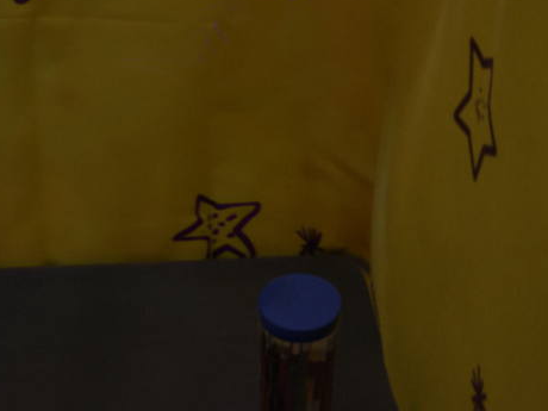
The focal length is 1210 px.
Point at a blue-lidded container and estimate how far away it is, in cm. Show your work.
Pixel: (288, 388)
Opposite edges: (257, 365), (335, 367)
Span in the image = √((335 - 257)² + (367 - 365)²) = 78 px
Real span ≈ 6.6 cm
Depth = focal length × real span / span in the image = 1210 × 6.6 / 78 = 102.4 cm
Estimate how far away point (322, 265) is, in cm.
133.9
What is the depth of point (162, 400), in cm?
117.5
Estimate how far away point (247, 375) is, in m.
1.203
